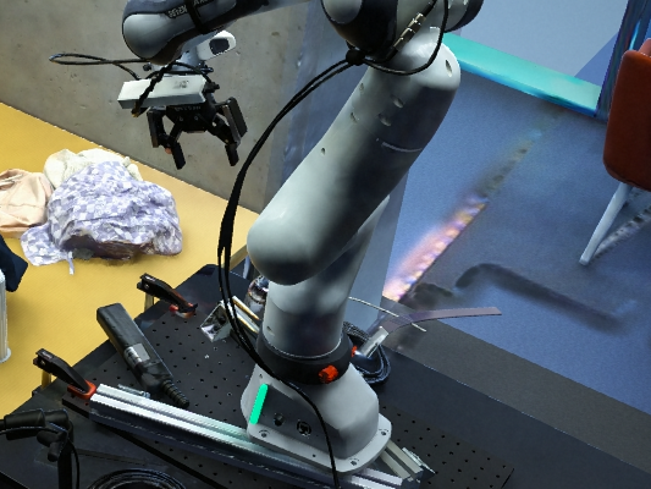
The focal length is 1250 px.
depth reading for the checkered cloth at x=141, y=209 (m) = 2.29
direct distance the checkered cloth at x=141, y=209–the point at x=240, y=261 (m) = 0.24
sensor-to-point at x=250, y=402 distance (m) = 1.76
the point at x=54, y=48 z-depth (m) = 2.58
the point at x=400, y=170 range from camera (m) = 1.51
